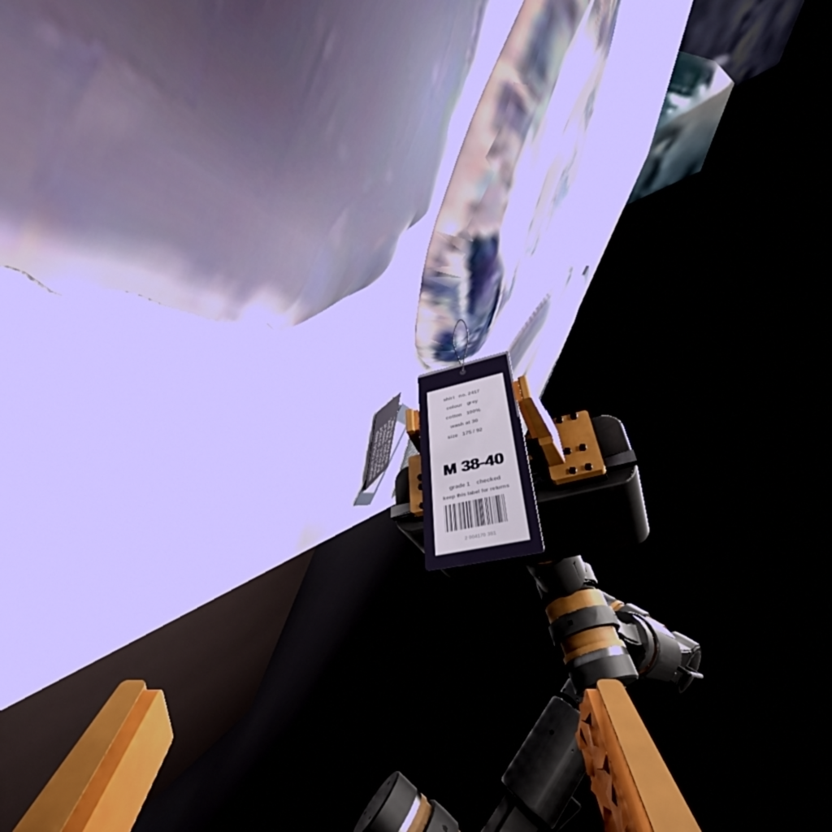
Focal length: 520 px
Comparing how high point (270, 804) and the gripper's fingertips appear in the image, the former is lower.
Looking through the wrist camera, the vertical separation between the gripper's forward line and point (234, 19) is 14.3 cm up.
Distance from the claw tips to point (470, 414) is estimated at 16.3 cm.
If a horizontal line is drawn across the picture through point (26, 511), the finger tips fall below it.
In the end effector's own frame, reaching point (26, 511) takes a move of 13.7 cm left, 2.0 cm down and 10.0 cm forward.
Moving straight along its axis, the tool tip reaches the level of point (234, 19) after 14.3 cm.
